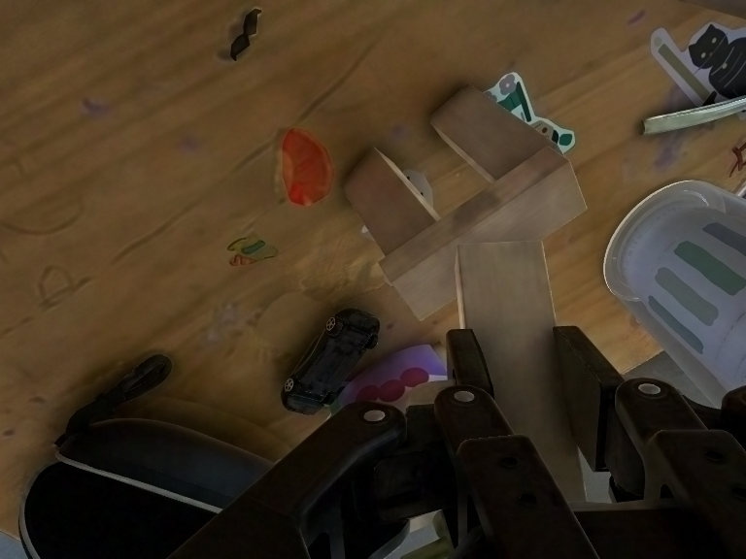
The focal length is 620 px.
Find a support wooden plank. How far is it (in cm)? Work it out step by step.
Pixel: (386, 186)
Endpoints: (359, 215), (409, 180)
Size in pixels = √((409 − 359)² + (215 − 180)²) = 61 px
Actual size ≈ 2.7 cm
Distance from the camera = focal length × actual size / size in pixels = 620 × 2.7 / 61 = 27.4 cm
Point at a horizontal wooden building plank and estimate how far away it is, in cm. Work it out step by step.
Pixel: (512, 213)
Endpoints: (398, 293), (573, 172)
Size in pixels = √((573 − 398)² + (293 − 172)²) = 213 px
Actual size ≈ 7.5 cm
Distance from the camera = focal length × actual size / size in pixels = 620 × 7.5 / 213 = 21.8 cm
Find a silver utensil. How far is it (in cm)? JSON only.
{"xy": [710, 111], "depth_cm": 33.0}
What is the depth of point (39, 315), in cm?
28.1
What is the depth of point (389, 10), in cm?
25.5
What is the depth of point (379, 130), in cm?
28.4
